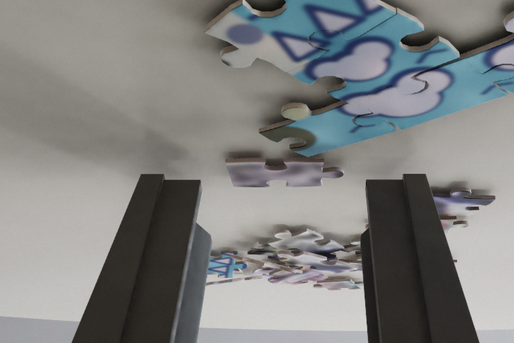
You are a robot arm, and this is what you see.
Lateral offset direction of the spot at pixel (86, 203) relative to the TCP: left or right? left
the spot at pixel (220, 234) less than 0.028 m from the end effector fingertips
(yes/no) no
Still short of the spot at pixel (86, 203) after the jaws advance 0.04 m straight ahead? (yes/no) no
